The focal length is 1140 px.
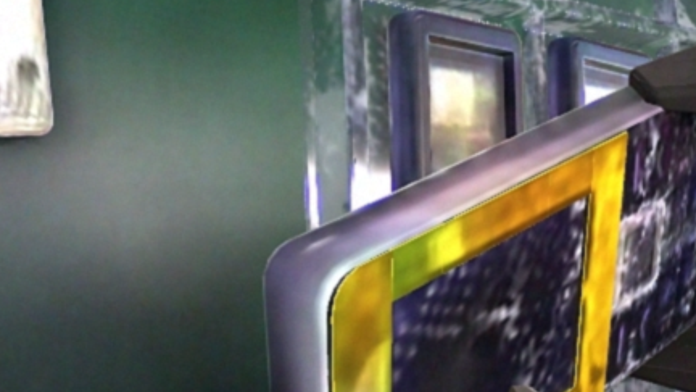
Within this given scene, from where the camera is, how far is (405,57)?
367 millimetres

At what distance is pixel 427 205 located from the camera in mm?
163

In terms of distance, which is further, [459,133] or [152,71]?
[459,133]

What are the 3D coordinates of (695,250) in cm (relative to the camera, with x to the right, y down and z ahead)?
(7.0, 1.1, 22.6)

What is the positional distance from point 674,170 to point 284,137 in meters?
0.162

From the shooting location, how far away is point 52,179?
0.975 feet

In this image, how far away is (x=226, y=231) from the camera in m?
0.331

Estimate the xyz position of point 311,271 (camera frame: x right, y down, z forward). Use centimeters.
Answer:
(-0.5, 1.0, 14.8)

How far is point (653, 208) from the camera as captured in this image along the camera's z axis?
8.11 inches

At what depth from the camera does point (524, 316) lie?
184mm

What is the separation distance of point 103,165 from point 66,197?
0.046 ft

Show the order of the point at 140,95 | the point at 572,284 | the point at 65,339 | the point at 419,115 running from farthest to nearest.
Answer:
the point at 419,115, the point at 140,95, the point at 65,339, the point at 572,284

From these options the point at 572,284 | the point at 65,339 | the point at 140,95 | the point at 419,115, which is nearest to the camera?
the point at 572,284

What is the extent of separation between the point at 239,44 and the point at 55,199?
7.6 centimetres

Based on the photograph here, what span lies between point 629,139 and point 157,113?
0.533ft

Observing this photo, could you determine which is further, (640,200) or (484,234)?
(640,200)

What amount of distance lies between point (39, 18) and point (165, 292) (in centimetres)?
8.1

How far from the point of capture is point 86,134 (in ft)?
0.999

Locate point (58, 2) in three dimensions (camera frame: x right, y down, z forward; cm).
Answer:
(-7.6, -5.1, 30.3)

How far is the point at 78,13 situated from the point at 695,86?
0.174 metres

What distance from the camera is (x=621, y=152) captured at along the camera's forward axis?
190 millimetres

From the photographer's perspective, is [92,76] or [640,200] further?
[92,76]

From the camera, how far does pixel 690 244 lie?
0.222 meters
